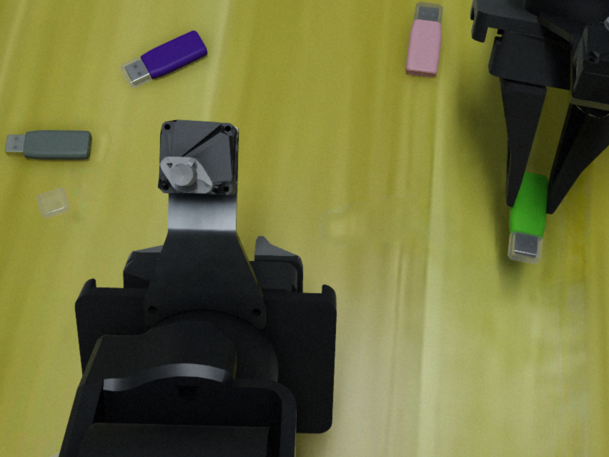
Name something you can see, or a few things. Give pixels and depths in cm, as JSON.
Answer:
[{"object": "grey usb drive", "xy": [78, 149], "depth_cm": 53.2}, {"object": "purple usb drive", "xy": [159, 64], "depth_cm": 55.5}, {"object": "pink usb drive", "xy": [428, 44], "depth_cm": 56.2}]

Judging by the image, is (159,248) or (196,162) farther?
(159,248)

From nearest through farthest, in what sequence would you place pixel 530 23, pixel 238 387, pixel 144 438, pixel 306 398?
1. pixel 144 438
2. pixel 238 387
3. pixel 306 398
4. pixel 530 23

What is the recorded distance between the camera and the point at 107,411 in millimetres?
304

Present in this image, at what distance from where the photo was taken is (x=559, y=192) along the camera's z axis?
17.60 inches

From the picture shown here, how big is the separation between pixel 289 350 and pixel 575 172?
0.181 meters

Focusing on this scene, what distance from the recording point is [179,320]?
33.6 centimetres

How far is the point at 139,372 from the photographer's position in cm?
30.0

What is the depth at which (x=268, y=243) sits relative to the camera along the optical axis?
0.410 meters

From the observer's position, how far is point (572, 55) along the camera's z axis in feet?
1.172

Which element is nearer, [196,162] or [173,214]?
[196,162]

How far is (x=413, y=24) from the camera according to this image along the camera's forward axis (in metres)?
0.569

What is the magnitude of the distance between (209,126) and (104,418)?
0.349 feet

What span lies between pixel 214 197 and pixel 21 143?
0.256 metres

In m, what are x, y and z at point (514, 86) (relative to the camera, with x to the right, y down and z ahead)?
(0.098, -0.066, 0.407)

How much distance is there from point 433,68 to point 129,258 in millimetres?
269

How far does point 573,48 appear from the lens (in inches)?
14.18

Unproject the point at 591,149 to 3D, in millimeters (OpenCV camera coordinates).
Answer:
(139, -38, 423)
